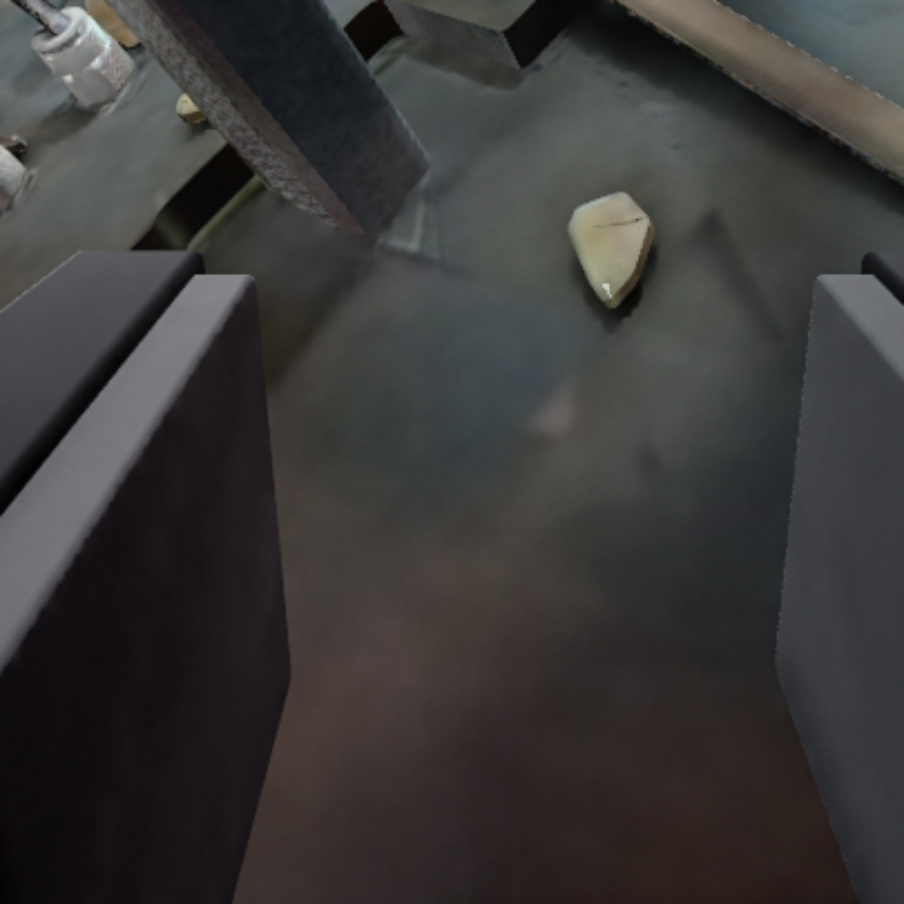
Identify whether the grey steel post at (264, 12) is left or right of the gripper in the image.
left

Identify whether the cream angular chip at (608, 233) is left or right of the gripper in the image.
right

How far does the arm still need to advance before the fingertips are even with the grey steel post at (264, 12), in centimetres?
18.5 centimetres

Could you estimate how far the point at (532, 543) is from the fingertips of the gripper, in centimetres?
14.4 centimetres

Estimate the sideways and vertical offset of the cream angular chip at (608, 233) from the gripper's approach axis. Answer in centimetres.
1.9 centimetres right; 3.1 centimetres down

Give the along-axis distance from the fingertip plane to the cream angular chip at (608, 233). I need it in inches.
6.5 inches

